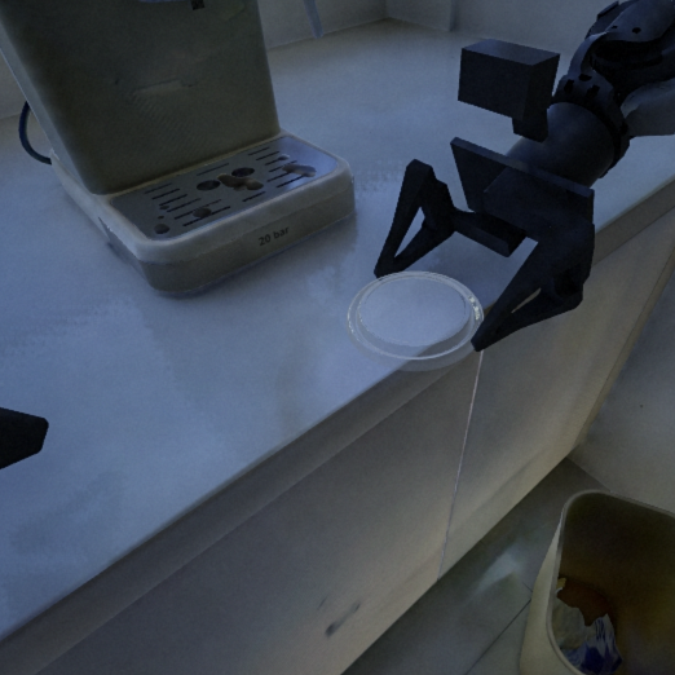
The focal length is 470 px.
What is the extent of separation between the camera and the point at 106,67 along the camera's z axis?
1.173 feet

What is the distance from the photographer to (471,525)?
766mm

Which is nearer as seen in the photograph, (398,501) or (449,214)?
(449,214)

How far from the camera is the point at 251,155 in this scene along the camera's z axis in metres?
0.434

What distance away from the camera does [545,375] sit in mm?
566

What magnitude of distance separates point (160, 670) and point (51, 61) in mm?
437

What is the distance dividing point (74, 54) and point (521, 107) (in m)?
0.300

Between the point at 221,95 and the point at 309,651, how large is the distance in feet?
2.015

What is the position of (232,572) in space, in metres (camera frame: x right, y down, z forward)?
(-0.075, 0.172, 0.343)

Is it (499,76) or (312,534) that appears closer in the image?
(499,76)

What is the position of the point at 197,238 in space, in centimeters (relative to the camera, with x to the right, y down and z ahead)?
(-9.7, -6.8, 34.6)

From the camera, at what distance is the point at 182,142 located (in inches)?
16.35

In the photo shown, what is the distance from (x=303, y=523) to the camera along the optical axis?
0.371 m

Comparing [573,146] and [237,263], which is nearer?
[573,146]

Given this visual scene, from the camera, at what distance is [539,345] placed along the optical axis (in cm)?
49.5

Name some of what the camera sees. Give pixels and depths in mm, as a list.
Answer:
- drip tray (322, 164): 409 mm
- coffee machine (139, 9): 352 mm
- clear plastic lid (391, 313): 294 mm

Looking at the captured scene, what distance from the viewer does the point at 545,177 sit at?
0.268 m

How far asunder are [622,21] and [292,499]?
1.250 feet
